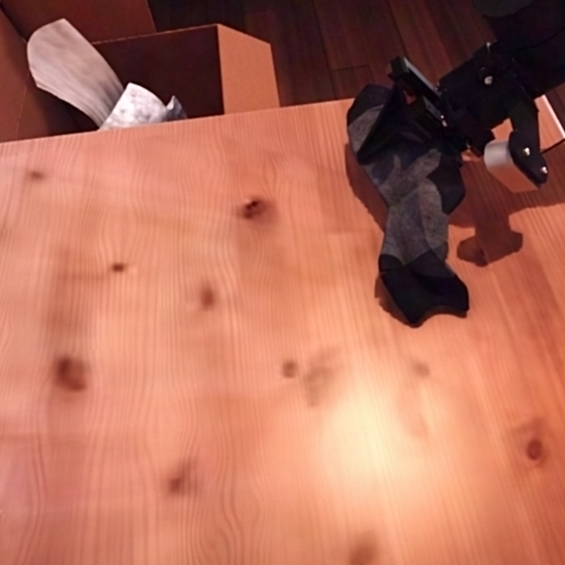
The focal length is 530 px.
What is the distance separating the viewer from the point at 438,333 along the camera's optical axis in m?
0.46

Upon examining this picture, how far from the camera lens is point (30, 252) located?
0.55 metres

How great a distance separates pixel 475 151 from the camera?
507 millimetres

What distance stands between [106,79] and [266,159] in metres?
0.28

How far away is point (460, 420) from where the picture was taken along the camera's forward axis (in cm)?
41.8

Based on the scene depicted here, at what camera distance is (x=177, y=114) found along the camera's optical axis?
0.76 metres

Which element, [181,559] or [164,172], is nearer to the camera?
[181,559]

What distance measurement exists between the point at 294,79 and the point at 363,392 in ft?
4.89

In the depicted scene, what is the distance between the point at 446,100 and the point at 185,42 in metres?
0.56

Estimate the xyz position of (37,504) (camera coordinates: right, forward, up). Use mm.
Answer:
(-193, 422, -174)

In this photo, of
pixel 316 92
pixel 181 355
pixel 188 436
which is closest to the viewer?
pixel 188 436

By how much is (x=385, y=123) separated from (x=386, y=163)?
37 millimetres

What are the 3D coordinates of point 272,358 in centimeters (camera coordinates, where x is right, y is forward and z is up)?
(-0.8, 46.0, -6.6)

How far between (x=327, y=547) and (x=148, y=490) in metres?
0.14

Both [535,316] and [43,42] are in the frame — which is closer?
[535,316]

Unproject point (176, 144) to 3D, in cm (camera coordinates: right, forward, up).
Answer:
(-12.0, 59.8, 15.8)

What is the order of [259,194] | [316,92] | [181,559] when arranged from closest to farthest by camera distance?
[181,559] < [259,194] < [316,92]

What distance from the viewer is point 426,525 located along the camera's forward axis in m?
0.38

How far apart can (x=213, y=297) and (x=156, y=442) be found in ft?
0.45

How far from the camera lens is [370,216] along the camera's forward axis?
52.2 cm

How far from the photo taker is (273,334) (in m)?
0.47

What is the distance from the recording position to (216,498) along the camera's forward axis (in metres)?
0.41
